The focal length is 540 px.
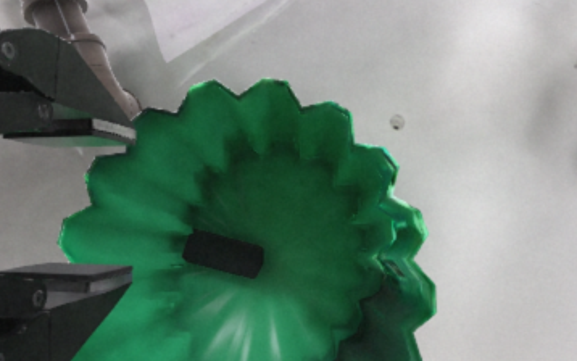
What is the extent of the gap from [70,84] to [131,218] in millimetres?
139

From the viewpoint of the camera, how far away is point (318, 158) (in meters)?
0.32

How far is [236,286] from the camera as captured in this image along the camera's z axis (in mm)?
312

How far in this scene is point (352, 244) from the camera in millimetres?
311

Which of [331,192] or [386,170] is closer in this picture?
[386,170]

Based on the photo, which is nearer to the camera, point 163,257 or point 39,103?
point 39,103

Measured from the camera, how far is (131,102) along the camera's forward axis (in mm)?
322

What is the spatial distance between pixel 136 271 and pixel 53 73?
0.17 m

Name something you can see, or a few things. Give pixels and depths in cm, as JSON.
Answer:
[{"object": "dark usb stick", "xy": [200, 244], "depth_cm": 31.0}]

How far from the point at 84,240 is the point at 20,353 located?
0.438 feet

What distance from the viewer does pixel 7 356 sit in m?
0.11

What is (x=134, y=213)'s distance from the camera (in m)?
0.26

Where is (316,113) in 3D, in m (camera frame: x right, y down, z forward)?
(0.013, -0.029, 0.238)

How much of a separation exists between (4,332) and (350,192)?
0.22 m

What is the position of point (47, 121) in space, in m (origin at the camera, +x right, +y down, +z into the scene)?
(-0.052, -0.013, 0.122)

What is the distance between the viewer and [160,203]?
291mm

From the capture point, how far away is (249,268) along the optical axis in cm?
30.7

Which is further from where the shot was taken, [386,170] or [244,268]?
[244,268]
